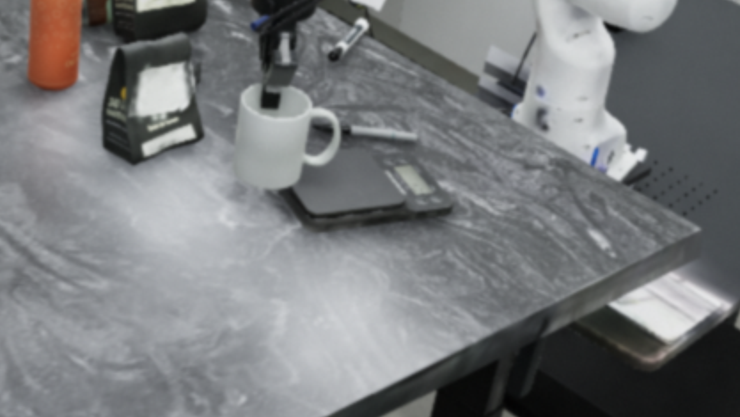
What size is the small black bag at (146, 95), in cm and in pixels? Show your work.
Actual size ≈ 14.8 cm
Edges: (139, 41), (155, 155)
Apparent size = √((155 - 139)² + (155 - 41)²) = 115 px
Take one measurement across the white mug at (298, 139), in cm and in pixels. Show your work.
Actual size ≈ 12.4 cm
Edges: (236, 132), (338, 145)
Apparent size = √((338 - 236)² + (145 - 132)²) = 103 px
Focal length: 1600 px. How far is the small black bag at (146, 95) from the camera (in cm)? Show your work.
Distance = focal length × actual size / apparent size = 1600 × 14.8 / 115 = 205.9 cm
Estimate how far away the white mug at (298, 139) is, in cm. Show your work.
Distance = focal length × actual size / apparent size = 1600 × 12.4 / 103 = 192.6 cm
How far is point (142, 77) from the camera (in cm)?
193.1
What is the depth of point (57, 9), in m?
2.030
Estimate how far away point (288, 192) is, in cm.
189.3
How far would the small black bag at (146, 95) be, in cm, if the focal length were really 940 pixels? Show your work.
Distance = focal length × actual size / apparent size = 940 × 14.8 / 115 = 121.0 cm
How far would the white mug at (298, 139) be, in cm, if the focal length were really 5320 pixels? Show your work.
Distance = focal length × actual size / apparent size = 5320 × 12.4 / 103 = 640.5 cm
